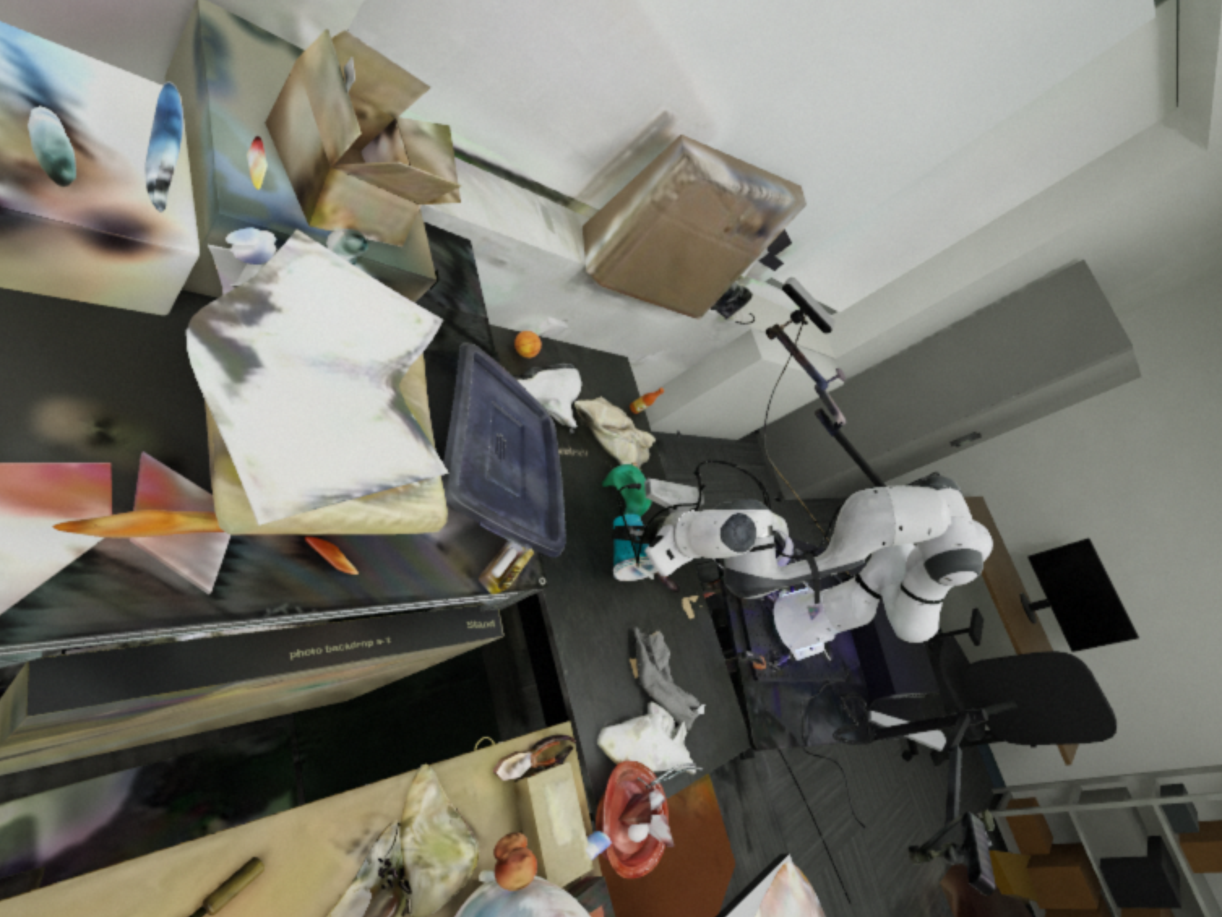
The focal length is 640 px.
Q: Test: the flat carton located at (671, 226) width greater than 0.74 meters? Write 1 for yes and 0 for no.
A: 0
